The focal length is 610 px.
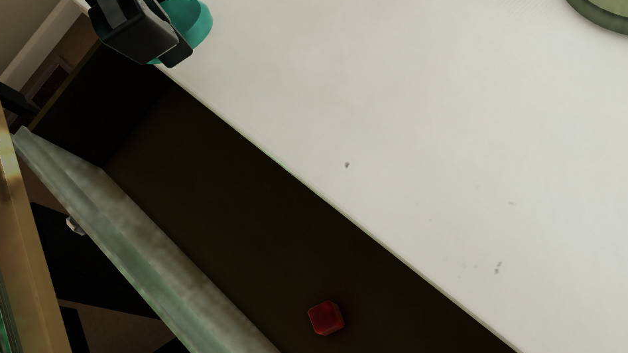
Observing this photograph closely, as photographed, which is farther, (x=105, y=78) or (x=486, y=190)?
(x=105, y=78)

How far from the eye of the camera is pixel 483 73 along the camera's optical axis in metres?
0.383

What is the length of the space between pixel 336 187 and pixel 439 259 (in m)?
0.082

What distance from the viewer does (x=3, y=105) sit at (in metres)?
0.847

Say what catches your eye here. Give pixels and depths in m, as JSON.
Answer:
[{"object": "red cube", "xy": [325, 322], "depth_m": 0.589}]

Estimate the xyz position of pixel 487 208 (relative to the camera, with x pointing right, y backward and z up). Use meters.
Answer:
(0.100, -0.353, -0.018)

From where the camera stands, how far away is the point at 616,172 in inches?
13.16

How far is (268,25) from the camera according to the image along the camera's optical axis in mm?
462

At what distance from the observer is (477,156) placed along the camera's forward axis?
14.42 inches

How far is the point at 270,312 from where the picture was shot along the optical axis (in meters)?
0.643

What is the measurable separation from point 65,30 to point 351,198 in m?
1.777

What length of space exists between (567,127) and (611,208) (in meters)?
0.053

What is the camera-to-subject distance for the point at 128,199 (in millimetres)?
755

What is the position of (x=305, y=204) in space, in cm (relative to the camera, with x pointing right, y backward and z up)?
(-1.0, -67.2, -3.0)

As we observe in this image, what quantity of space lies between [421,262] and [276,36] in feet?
0.669

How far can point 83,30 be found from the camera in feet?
6.169

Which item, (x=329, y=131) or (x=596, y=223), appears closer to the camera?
(x=596, y=223)

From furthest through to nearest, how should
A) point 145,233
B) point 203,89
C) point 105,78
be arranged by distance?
1. point 105,78
2. point 145,233
3. point 203,89
